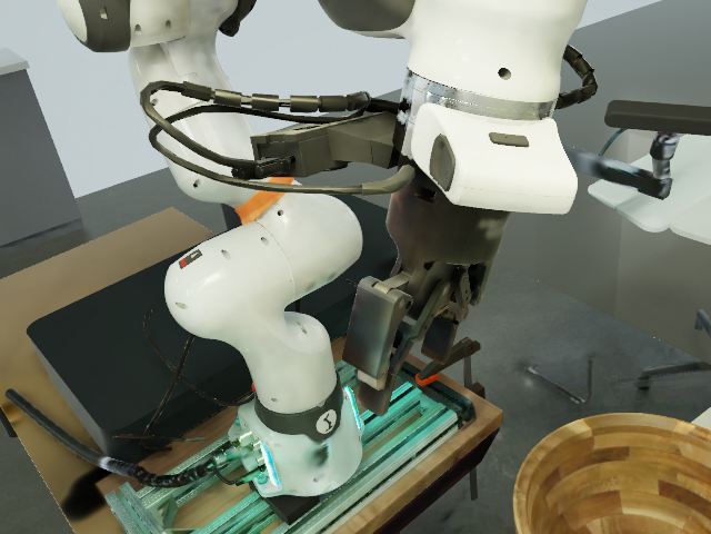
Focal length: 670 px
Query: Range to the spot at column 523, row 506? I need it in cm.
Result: Around 76.2 centimetres.
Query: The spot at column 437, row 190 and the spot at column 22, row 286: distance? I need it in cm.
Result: Around 153.4 centimetres.
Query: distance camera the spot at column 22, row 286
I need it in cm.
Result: Around 164.7 centimetres.
